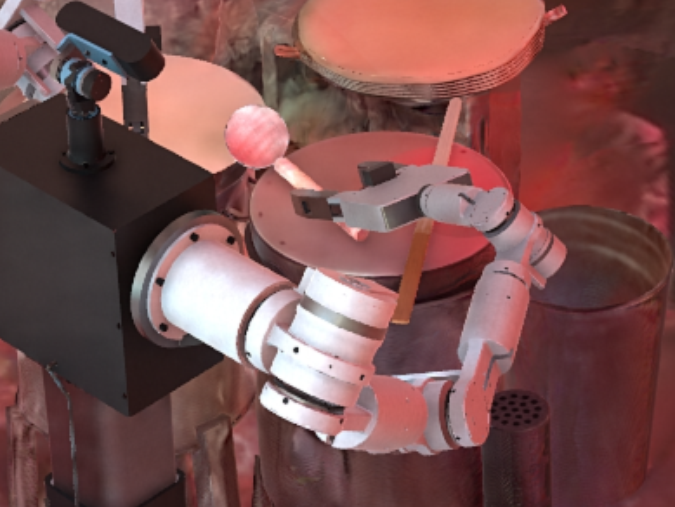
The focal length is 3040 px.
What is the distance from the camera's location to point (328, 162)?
14.993 ft

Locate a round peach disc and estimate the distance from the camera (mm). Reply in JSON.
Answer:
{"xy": [425, 23], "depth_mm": 4880}

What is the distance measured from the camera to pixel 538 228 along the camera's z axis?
4039 mm

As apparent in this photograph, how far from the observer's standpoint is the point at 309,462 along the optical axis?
179.18 inches

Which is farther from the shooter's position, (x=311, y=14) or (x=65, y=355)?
(x=311, y=14)

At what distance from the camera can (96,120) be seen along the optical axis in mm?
3678

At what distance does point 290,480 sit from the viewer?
180.76 inches

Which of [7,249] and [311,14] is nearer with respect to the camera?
[7,249]

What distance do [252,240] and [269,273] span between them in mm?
891

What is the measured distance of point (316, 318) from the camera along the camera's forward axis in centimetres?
349.5

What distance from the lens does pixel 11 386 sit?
5461mm

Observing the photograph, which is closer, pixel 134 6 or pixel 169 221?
pixel 169 221

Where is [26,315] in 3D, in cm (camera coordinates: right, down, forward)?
(-39.2, 7.8, 382.5)

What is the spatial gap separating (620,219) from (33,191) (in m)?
1.645

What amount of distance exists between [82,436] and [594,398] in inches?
51.92

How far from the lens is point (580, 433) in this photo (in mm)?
5034

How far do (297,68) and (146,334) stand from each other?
145.5cm

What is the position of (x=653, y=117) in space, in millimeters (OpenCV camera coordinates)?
(633, -273, 6118)
